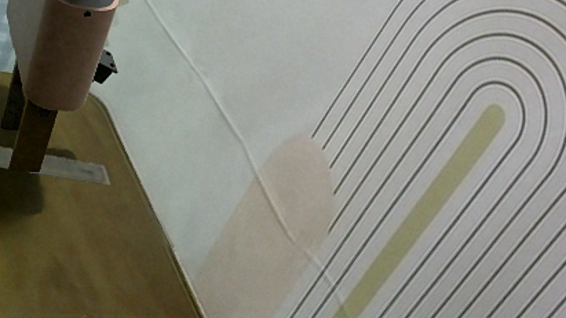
Input: What's the depth to point [2, 266] in inches?
Output: 30.7 inches
Input: What's the depth to point [86, 196] in inches?
Output: 35.2 inches
Input: What's the depth to point [22, 127] in inches?
Output: 32.4 inches
